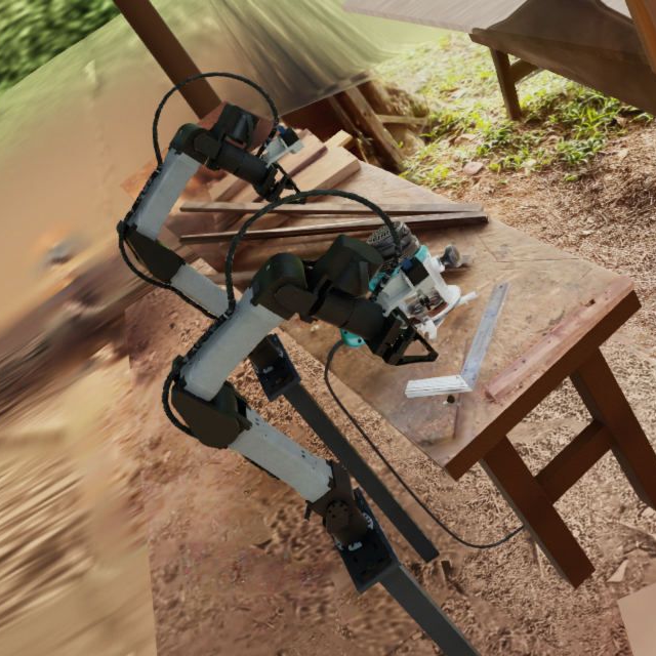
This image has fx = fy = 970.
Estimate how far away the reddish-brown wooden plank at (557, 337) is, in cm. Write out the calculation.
Physical span ≈ 34.0 cm
Edges: (490, 393), (630, 278)
Apparent span = sqrt((630 - 490)^2 + (393 - 278)^2) = 181 px
Distance = focal length * physical span / apparent span = 970 * 34.0 / 181 = 182.2 cm
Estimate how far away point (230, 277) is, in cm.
134.8
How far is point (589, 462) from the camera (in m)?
2.23
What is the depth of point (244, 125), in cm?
195.0
